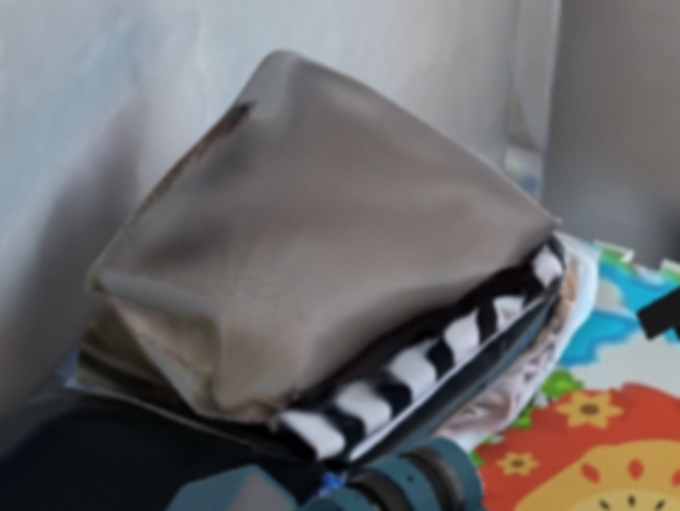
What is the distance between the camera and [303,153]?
2.913 m

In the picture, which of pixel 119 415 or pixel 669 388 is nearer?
pixel 119 415

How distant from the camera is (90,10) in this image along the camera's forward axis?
286.4 centimetres

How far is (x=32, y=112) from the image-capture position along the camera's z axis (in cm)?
281.9

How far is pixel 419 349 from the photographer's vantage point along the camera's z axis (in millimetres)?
2825

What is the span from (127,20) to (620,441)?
523 millimetres

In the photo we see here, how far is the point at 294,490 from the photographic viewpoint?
2734mm

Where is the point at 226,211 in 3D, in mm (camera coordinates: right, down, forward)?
(-89, -34, 2868)

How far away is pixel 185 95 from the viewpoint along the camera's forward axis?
3.085 m

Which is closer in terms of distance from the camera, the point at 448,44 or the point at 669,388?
the point at 669,388

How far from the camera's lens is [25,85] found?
9.164 feet

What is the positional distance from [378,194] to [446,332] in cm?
13.2

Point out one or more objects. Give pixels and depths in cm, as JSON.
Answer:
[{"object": "folded pale pink garment", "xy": [502, 398], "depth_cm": 292.8}, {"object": "folded taupe fabric", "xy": [296, 161], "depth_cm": 290.7}]

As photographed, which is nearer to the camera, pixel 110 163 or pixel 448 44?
pixel 110 163

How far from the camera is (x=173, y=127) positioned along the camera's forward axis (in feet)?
10.107

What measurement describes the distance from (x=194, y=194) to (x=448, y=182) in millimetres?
206

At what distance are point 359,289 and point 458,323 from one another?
8.5cm

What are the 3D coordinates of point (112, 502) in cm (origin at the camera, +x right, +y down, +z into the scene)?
(-16.7, 18.1, 267.9)
